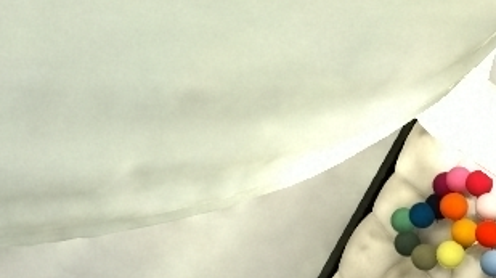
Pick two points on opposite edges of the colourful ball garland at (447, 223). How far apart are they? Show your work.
Physical size ≈ 10.3 cm
Opposite edges: (443, 172), (451, 267)
Size in the image = √((451 − 443)² + (267 − 172)²) = 95 px
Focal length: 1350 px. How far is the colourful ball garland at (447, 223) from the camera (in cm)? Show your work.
Distance from the camera = focal length × physical size / size in the image = 1350 × 10.3 / 95 = 146.4 cm
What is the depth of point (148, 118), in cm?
86.8
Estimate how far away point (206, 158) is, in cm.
91.6
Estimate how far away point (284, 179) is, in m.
0.985
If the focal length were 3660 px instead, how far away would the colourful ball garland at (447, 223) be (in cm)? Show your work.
Distance from the camera = focal length × physical size / size in the image = 3660 × 10.3 / 95 = 396.8 cm
